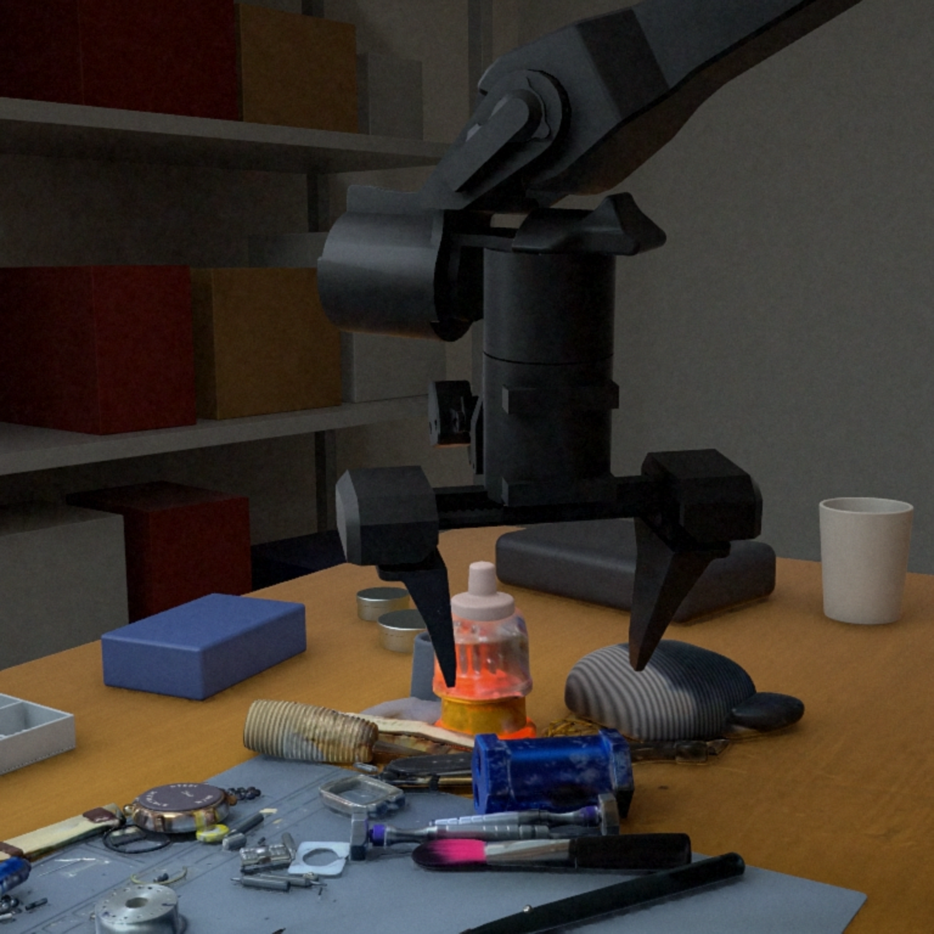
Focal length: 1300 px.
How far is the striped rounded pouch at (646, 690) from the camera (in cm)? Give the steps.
Real span ≈ 11.0 cm
Edge pixels: (564, 690), (756, 690)
Span in pixels = 756 - 564 = 192 px
Depth = focal length · real span / span in pixels = 1300 · 11.0 / 192 = 74.5 cm
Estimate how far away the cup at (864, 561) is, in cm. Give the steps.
Real span ≈ 6.0 cm
Edge pixels: (822, 561), (906, 561)
Span in pixels = 906 - 822 = 84 px
Depth = focal length · real span / span in pixels = 1300 · 6.0 / 84 = 92.9 cm
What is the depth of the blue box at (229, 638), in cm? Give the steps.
Real span ≈ 14.2 cm
Edge pixels: (104, 685), (305, 611)
Span in pixels = √((305 - 104)² + (685 - 611)²) = 214 px
Depth = focal length · real span / span in pixels = 1300 · 14.2 / 214 = 86.3 cm
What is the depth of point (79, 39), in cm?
163.5
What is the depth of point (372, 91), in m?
2.094
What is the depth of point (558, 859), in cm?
56.7
